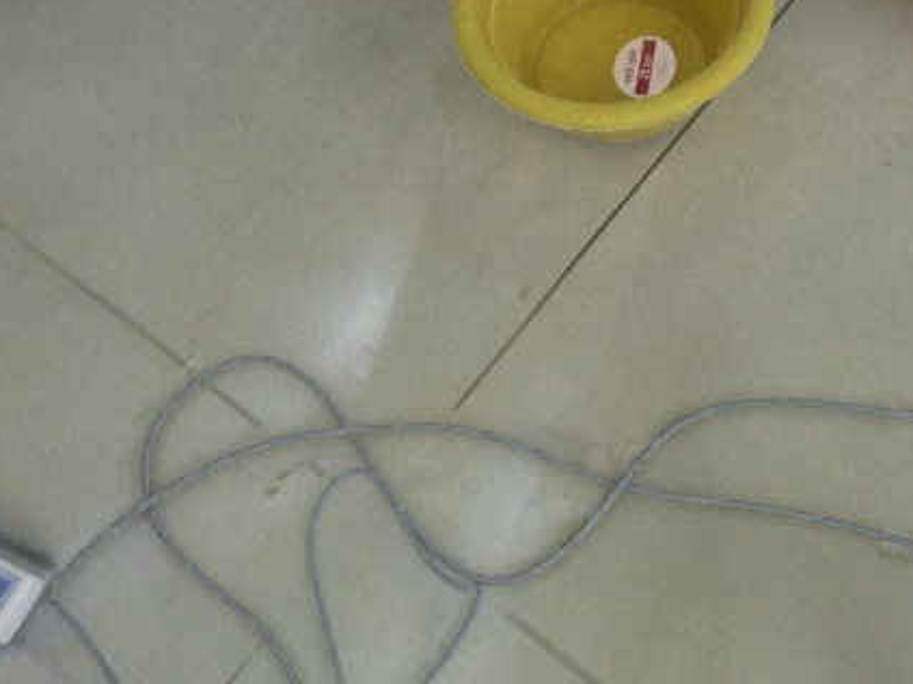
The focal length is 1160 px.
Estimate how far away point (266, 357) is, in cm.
106.3
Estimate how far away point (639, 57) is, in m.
1.17
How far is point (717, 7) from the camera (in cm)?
114.0
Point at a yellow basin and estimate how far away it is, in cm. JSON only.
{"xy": [603, 63], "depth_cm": 117.6}
